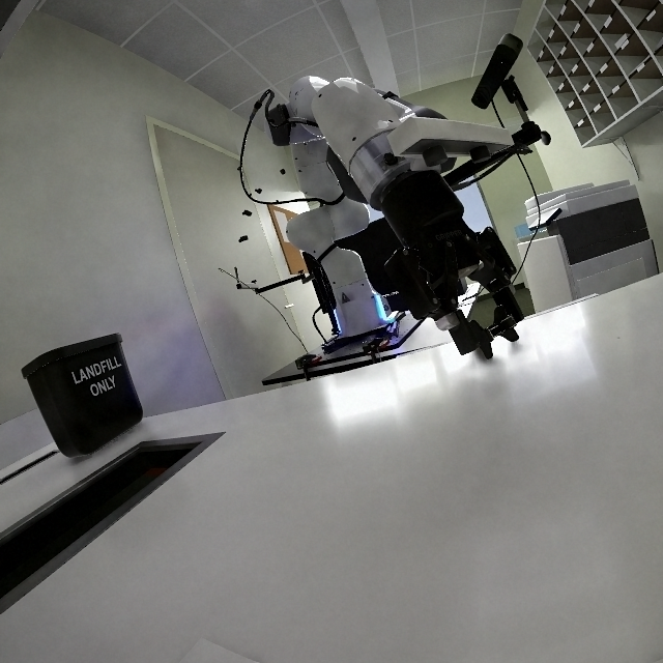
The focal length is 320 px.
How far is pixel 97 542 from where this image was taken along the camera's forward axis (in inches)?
5.67

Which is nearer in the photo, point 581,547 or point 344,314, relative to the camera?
point 581,547

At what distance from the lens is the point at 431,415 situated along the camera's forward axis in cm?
20.5

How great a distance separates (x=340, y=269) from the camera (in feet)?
2.919

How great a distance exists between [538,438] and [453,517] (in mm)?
62

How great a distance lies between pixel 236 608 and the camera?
8.8 centimetres

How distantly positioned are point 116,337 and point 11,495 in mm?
327

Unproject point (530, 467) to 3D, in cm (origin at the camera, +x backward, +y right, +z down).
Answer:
(-11.4, 8.7, 6.0)

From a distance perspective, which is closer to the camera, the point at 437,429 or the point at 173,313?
the point at 437,429

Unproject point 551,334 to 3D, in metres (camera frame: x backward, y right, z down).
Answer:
(-0.255, 0.206, 0.002)

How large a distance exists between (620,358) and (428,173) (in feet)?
0.744

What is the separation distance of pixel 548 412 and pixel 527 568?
102mm

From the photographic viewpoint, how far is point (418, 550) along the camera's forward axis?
0.097 m

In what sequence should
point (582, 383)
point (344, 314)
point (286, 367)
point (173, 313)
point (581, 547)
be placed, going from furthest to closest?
point (173, 313) > point (286, 367) > point (344, 314) > point (582, 383) > point (581, 547)

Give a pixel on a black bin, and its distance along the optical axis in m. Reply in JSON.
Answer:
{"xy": [94, 376], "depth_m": 0.413}

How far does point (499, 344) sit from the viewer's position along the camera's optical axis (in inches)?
11.37

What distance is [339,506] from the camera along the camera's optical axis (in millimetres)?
143

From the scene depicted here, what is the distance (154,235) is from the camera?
120.0 centimetres
